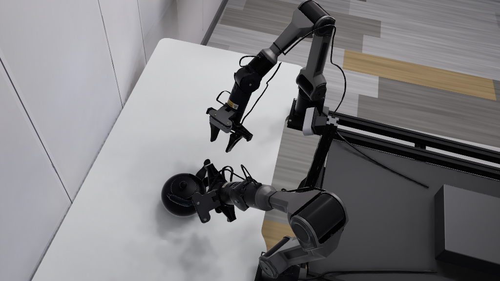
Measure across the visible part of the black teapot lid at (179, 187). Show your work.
Physical size ~ 7.3 cm
Edges: (170, 187), (196, 187)
Apparent size = 196 - 170 = 26 px
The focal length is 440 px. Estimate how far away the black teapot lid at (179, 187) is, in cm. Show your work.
Distance = focal length * physical size / apparent size = 440 * 7.3 / 26 = 123.5 cm
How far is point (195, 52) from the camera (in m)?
1.755
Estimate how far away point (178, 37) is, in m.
2.313
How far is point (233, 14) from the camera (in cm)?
312.5
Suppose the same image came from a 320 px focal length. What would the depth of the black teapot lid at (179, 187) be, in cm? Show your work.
Distance = focal length * physical size / apparent size = 320 * 7.3 / 26 = 89.8 cm
